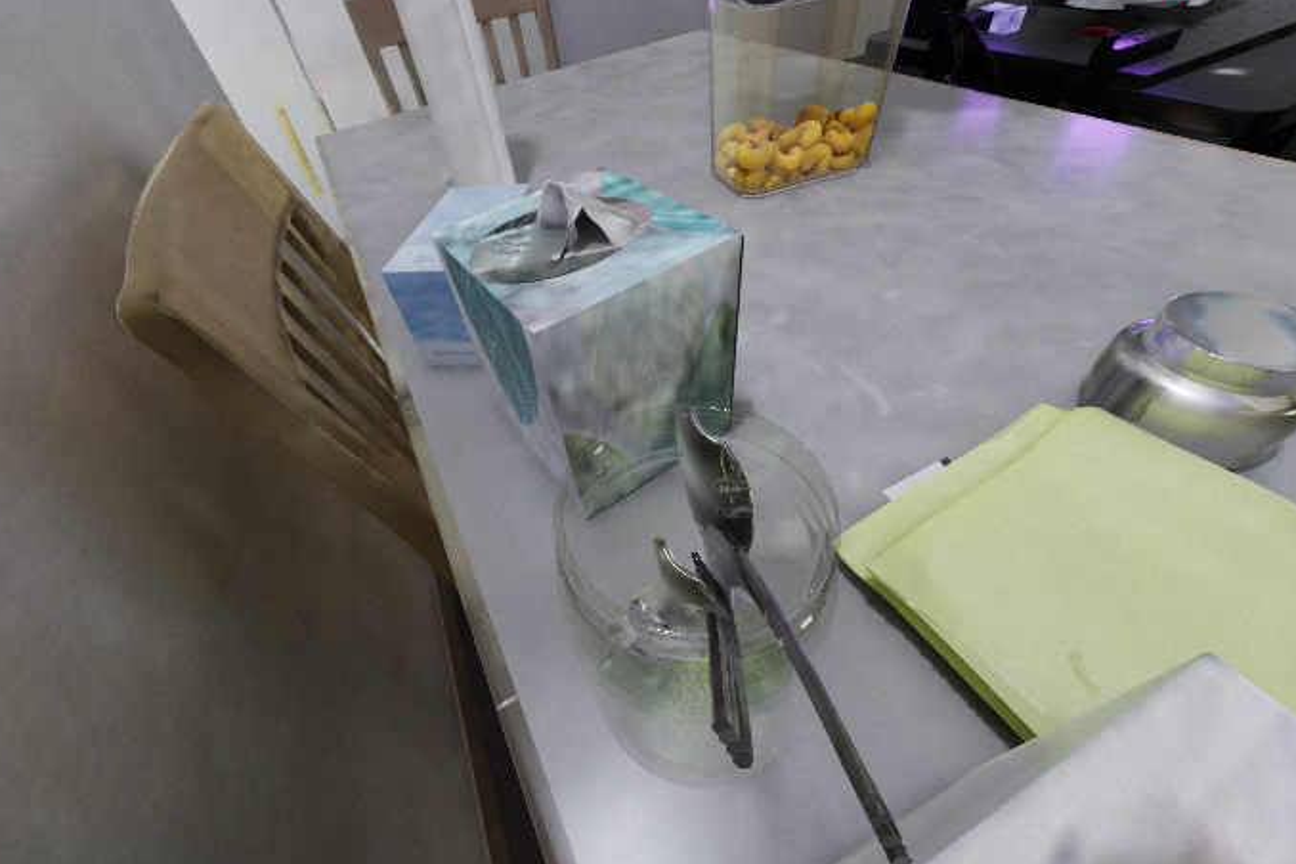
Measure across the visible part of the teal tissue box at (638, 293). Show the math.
Real size ≈ 15.2 cm
Edges: (481, 363), (743, 247)
Size in the image = sqrt((743 - 481)^2 + (363 - 247)^2) = 287 px
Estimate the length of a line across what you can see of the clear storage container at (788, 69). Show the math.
Real size ≈ 16.0 cm
Edges: (709, 83), (888, 79)
Size in the image = sqrt((888 - 709)^2 + (83 - 79)^2) = 179 px
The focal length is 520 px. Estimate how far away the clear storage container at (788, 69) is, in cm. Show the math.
Depth = focal length * real size / size in the image = 520 * 16.0 / 179 = 46.5 cm
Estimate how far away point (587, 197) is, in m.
0.232
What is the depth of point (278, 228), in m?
0.504
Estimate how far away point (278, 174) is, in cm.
55.3
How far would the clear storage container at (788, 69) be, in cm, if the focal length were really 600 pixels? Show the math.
Depth = focal length * real size / size in the image = 600 * 16.0 / 179 = 53.6 cm
